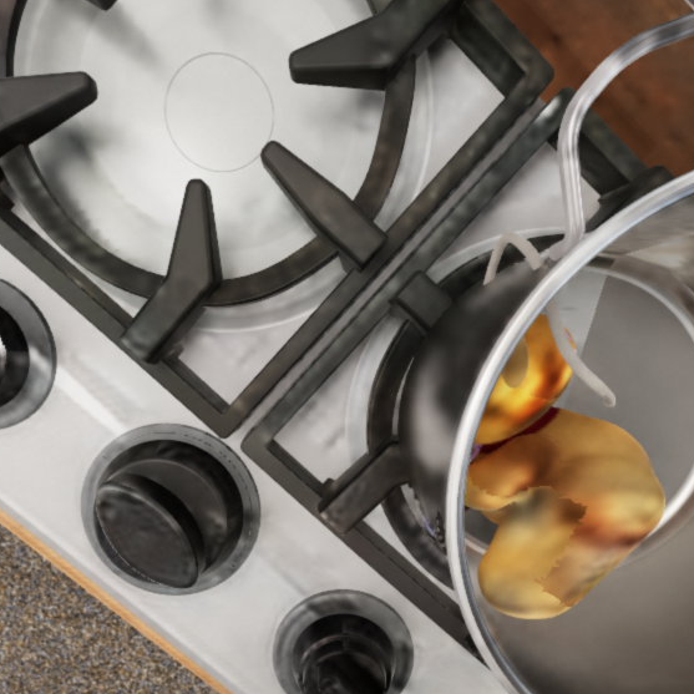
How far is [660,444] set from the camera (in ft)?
0.420

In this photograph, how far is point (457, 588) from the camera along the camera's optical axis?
6.1cm

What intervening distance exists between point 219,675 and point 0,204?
0.550ft

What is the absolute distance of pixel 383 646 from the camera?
13.7 cm

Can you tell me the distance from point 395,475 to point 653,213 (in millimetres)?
86

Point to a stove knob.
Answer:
(338, 675)

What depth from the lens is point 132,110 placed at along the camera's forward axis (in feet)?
0.488

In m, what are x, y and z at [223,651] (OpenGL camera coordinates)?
(-0.045, -0.109, -0.142)

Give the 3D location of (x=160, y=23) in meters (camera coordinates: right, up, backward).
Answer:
(-0.057, 0.091, -0.149)

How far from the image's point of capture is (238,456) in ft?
0.468

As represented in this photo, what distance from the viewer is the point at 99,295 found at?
0.135 m

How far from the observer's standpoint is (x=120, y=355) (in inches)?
5.57

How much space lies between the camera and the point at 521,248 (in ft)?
0.282

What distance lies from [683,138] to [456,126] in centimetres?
7.5
